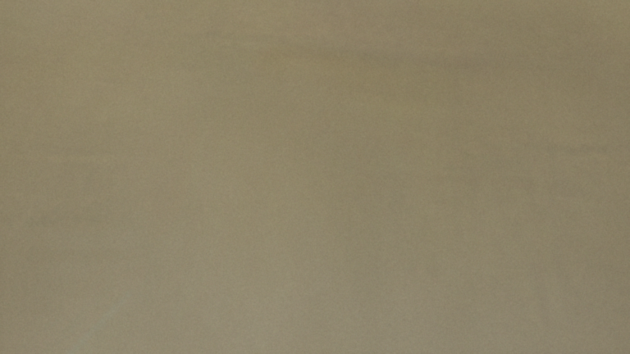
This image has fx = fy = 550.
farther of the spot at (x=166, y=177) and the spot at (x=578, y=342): the spot at (x=166, y=177)
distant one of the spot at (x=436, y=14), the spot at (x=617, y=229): the spot at (x=436, y=14)
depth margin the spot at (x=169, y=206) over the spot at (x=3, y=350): 0.03 m
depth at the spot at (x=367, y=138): 0.23 m
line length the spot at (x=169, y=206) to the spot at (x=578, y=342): 0.15 m
